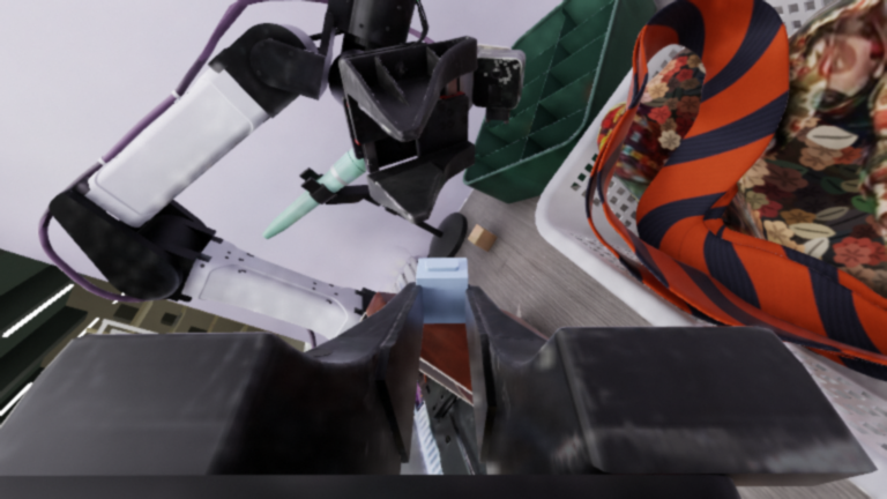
- distance camera the dark floral tie seen at (828, 169)
Round it. Write numbers in words.
- Twenty-one centimetres.
- Relative to the hand, does the dark floral tie seen at (828, 169) fall on the left or right?
- Right.
